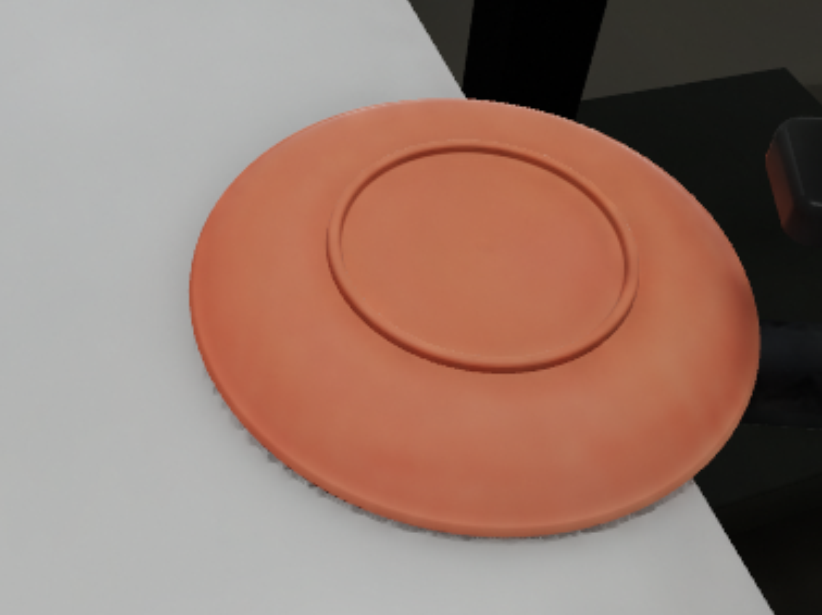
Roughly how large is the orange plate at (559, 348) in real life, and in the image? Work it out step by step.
True size ≈ 9.3 cm
Edges: (191, 317), (758, 317)
Apparent size = 758 − 191 = 567 px
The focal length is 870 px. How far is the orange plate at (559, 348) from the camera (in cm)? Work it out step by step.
Distance = focal length × true size / apparent size = 870 × 9.3 / 567 = 14.3 cm
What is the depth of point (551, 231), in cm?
15.0
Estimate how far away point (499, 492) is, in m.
0.121
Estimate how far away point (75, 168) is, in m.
0.162
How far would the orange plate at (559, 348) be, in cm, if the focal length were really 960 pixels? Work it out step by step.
Distance = focal length × true size / apparent size = 960 × 9.3 / 567 = 15.7 cm
